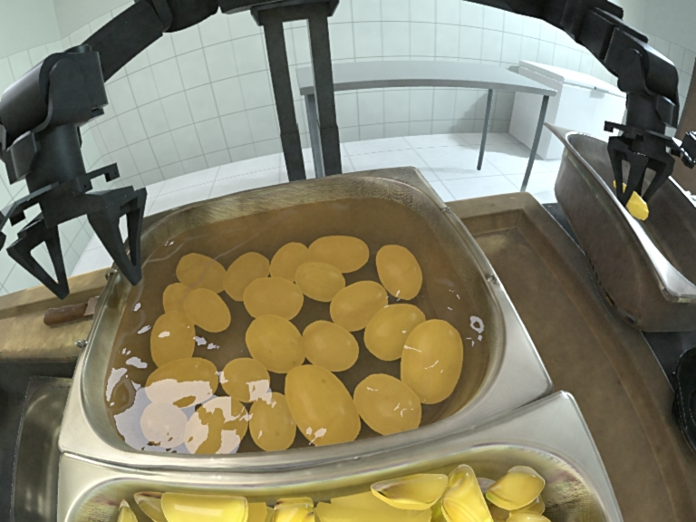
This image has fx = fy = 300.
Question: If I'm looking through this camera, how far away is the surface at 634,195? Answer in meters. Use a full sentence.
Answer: From the lens, the surface at 634,195 is about 0.257m away.

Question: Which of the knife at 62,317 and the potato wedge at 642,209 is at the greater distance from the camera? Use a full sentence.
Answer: Between the knife at 62,317 and the potato wedge at 642,209, the object deeper in the scene is the knife.

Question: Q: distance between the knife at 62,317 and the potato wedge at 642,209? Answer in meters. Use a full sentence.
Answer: The distance separating the knife at 62,317 and the potato wedge at 642,209 is roughly 0.788m.

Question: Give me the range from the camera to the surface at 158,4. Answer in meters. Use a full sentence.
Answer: The depth of the surface at 158,4 is 0.293m.

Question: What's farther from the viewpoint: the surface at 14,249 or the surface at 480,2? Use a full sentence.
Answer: Out of the surface at 14,249 and the surface at 480,2, the one further from the camera is the surface at 480,2.

